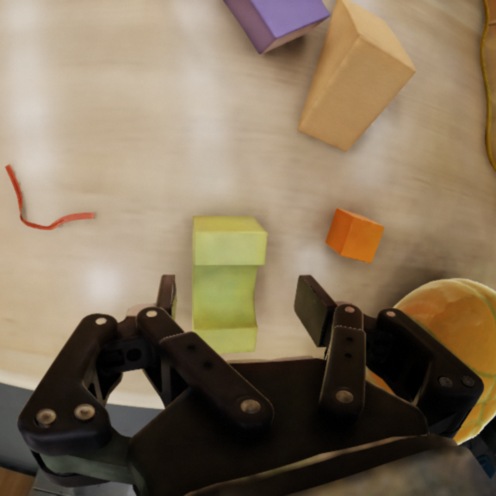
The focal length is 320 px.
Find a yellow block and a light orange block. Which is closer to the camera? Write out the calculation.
Yellow block: at (213, 302), depth ≈ 18.9 cm
Light orange block: at (351, 50), depth ≈ 12.3 cm
Depths: 12.3 < 18.9
Closer: light orange block
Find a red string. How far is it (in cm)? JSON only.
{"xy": [18, 194], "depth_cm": 18.0}
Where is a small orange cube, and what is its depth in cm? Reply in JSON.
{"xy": [356, 244], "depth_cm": 18.0}
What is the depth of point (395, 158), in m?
0.187
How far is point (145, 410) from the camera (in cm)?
154.0
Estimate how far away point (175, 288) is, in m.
0.141
